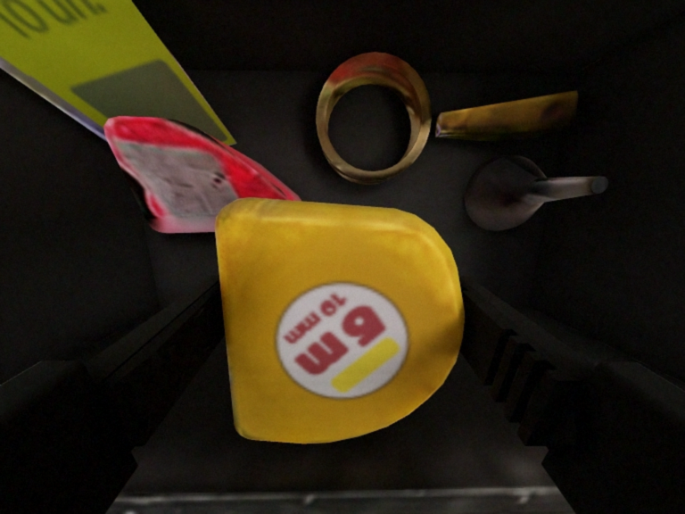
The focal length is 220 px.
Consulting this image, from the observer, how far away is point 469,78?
17.1 centimetres

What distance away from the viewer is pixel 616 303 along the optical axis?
5.76 inches

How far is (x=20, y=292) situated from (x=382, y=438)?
20.2 cm

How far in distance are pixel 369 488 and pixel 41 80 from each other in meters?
0.242

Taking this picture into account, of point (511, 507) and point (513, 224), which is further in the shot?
point (513, 224)

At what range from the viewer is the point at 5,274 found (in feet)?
0.369

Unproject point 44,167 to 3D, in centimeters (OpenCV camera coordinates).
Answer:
(-17.7, -5.3, 12.8)

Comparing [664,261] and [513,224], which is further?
[513,224]

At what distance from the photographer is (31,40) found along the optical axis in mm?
99

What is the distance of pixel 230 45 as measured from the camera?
144 mm

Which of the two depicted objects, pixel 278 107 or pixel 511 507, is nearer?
pixel 511 507

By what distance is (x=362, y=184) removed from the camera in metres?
0.187

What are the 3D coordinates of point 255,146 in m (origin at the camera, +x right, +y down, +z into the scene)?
(-0.072, -0.092, 0.180)

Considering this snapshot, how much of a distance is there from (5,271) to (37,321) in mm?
32

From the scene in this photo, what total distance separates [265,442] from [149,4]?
0.738 feet

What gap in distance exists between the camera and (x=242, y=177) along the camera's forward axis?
4.97 inches

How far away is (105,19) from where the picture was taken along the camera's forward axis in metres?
0.098
